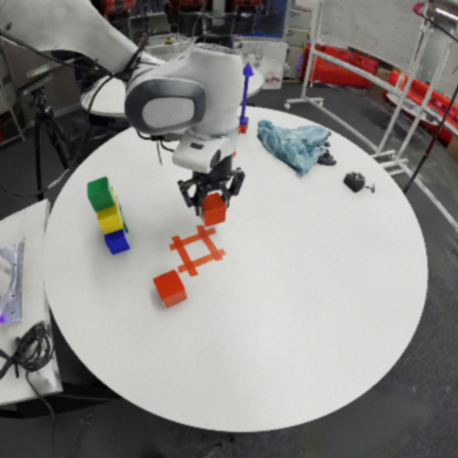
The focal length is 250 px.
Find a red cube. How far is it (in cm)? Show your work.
Pixel: (213, 216)
Endpoints: (212, 225), (215, 192)
Span in the image = sqrt((215 - 212)^2 + (225 - 192)^2) = 33 px
Real span: about 7.2 cm
Distance from the camera = focal length * real span / span in the image = 250 * 7.2 / 33 = 54.5 cm
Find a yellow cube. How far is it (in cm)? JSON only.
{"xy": [112, 217], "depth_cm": 48.7}
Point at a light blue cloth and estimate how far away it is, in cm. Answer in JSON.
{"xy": [300, 157], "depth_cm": 74.9}
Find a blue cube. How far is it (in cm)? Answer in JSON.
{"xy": [119, 240], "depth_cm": 51.3}
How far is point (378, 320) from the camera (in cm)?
47.1
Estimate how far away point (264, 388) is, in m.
0.389
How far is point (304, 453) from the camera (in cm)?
78.5
